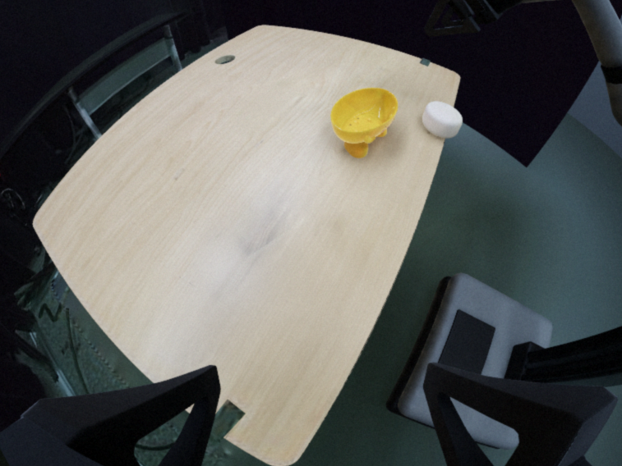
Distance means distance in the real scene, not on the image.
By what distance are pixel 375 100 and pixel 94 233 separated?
468 millimetres

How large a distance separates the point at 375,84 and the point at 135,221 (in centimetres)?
47.6

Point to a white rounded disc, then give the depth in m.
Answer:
[432, 117], 0.366 m

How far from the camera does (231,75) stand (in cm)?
48.4

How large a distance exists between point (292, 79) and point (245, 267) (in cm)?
37.9

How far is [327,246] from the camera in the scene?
30.0cm

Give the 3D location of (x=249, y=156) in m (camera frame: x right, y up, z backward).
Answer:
(-0.087, 0.109, -0.366)

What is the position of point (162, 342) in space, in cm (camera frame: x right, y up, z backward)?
(-16.1, -11.8, -24.6)

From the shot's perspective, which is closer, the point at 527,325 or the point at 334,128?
the point at 334,128

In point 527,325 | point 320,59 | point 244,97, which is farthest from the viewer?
point 527,325

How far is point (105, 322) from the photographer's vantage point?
25.1cm

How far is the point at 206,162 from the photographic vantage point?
363 mm

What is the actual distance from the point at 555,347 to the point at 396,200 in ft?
1.965

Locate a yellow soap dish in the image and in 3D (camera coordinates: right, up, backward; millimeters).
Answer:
(360, 130), at (70, 146, -360)

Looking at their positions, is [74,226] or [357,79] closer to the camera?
[74,226]

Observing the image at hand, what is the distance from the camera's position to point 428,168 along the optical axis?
356 mm

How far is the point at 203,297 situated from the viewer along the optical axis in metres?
0.271

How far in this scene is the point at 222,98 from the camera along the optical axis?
1.452 feet

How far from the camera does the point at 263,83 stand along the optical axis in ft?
1.517
